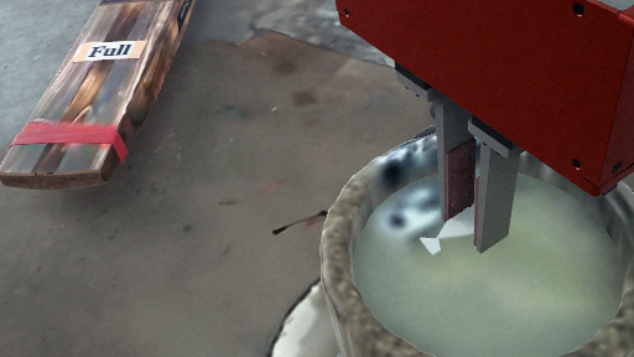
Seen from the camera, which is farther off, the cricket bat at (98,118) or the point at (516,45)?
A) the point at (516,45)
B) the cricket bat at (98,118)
B) the cricket bat at (98,118)
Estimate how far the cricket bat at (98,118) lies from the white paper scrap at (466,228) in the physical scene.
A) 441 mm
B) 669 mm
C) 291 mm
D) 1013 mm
A) 441 mm
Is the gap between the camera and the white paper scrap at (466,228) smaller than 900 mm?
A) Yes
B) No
A) Yes
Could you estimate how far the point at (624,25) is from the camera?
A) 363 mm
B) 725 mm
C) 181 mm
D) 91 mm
C) 181 mm
